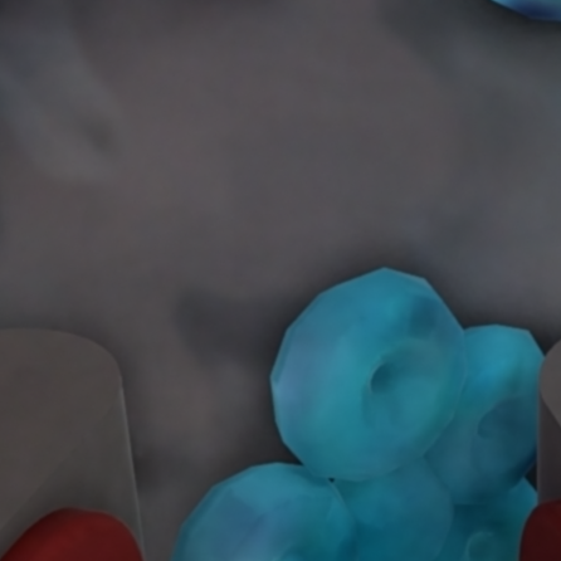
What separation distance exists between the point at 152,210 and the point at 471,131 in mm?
31

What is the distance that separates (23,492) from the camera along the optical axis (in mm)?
67

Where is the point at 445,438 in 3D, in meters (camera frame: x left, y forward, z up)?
(-0.012, 0.086, -0.012)

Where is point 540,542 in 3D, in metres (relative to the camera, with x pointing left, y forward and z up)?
(-0.015, 0.067, -0.015)

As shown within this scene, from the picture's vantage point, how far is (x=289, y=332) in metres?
0.079

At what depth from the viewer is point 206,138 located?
0.099 meters

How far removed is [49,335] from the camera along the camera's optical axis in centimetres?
8.4

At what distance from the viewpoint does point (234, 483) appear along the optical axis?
0.260 ft

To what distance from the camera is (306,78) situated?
0.306 feet

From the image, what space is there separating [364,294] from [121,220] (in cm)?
3.5

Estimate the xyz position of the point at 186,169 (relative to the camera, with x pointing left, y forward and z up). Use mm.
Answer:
(8, 101, 10)

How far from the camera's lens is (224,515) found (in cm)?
7.8

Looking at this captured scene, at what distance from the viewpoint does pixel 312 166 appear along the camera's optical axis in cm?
9.6

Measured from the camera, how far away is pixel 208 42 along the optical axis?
0.096m
